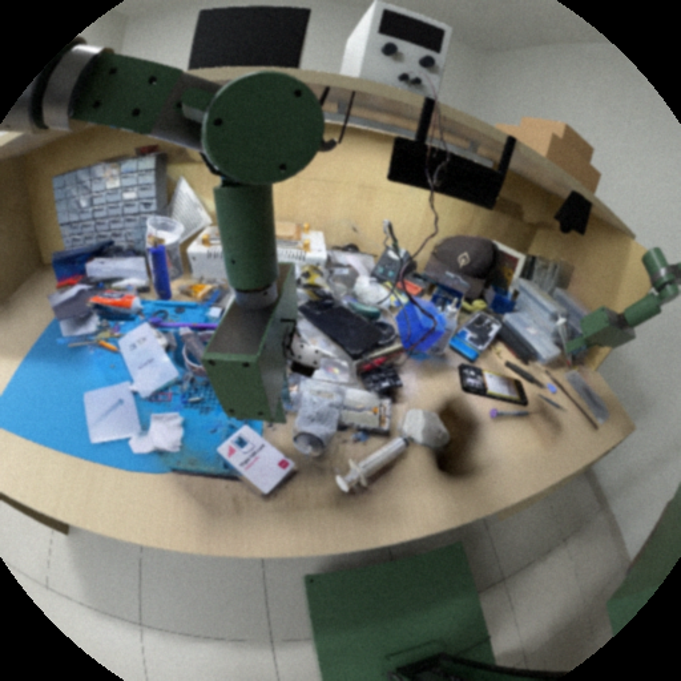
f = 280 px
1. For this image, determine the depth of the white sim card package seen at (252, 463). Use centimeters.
~30.7 centimetres
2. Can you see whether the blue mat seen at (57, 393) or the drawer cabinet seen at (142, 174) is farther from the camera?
the drawer cabinet
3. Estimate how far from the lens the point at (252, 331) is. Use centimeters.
~19.5 centimetres
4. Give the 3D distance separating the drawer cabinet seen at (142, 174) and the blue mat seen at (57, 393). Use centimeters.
~52.5 centimetres
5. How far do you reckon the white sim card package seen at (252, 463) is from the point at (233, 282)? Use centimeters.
~22.5 centimetres
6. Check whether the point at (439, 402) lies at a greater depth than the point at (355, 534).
yes
